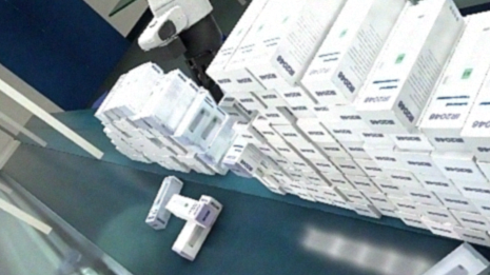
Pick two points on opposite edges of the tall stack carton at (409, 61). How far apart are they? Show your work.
True span ≈ 6.6 cm
Endpoints: (385, 50), (438, 76)
Span in the image = sqrt((438 - 385)^2 + (76 - 50)^2) = 59 px
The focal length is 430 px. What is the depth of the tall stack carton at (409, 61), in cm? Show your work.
Distance = focal length * true span / span in the image = 430 * 6.6 / 59 = 48.1 cm
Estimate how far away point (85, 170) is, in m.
2.279
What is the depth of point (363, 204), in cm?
77.0
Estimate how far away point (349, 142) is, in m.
0.619
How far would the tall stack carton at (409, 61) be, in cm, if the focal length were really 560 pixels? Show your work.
Distance = focal length * true span / span in the image = 560 * 6.6 / 59 = 62.6 cm
